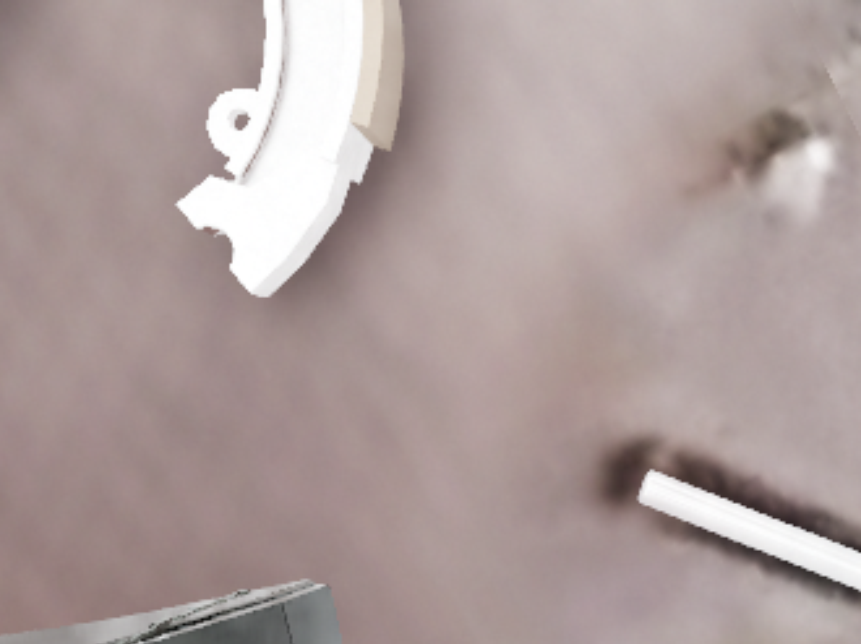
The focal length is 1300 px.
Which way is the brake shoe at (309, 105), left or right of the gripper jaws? left
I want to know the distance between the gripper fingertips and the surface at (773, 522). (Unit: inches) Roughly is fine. 5 inches
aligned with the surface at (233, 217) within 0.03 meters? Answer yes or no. no
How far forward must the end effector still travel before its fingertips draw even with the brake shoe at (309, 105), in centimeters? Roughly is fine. 13 centimeters
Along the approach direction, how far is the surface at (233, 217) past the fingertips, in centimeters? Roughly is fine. 12 centimeters
